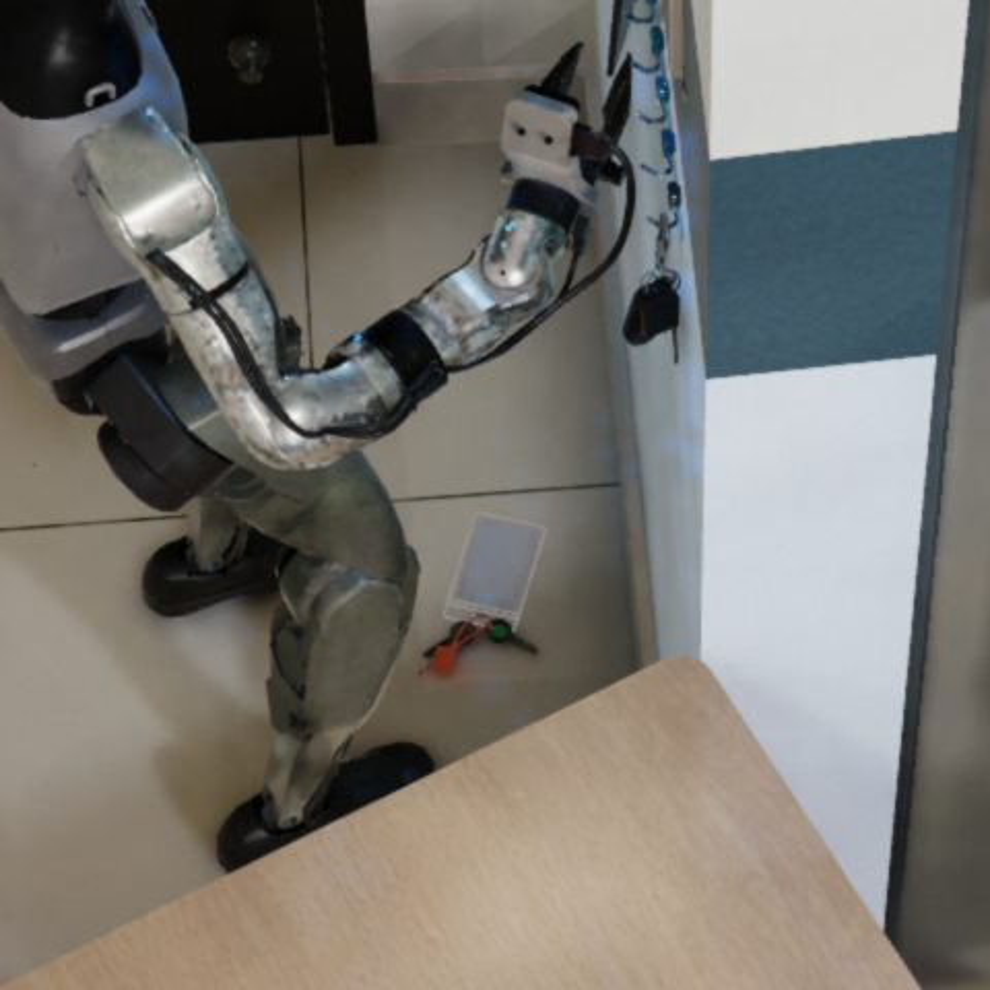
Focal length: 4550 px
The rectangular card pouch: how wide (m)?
0.07 m.

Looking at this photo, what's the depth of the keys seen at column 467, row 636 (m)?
4.07 m.

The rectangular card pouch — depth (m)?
4.12 m.

